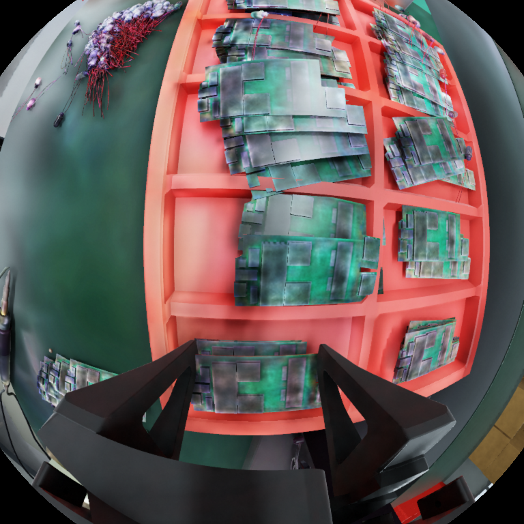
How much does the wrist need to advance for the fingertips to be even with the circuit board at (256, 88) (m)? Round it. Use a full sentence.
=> For the fingertips to be even with the circuit board at (256, 88), the arm must advance 0.03m.
